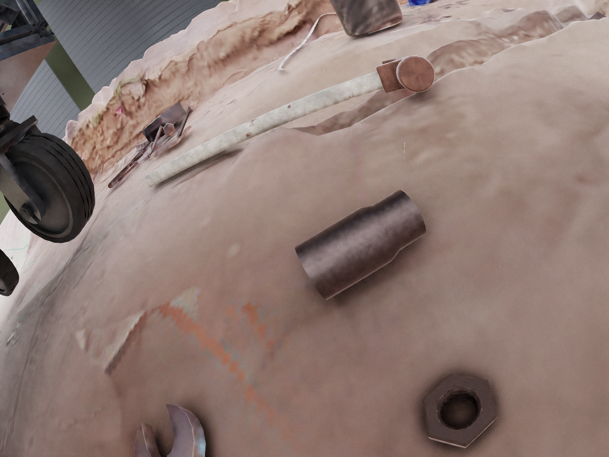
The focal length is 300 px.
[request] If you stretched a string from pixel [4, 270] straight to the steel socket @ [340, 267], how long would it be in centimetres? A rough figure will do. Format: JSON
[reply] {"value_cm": 69}
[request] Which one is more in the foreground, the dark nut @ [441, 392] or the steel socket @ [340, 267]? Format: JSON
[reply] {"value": "dark nut"}
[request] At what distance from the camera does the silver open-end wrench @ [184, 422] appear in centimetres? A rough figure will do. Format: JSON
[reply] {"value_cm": 8}
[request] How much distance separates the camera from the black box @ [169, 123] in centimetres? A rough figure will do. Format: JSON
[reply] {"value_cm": 56}
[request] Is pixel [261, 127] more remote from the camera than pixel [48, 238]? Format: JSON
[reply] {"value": false}
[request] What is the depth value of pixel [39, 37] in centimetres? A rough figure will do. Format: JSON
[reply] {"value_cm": 20}
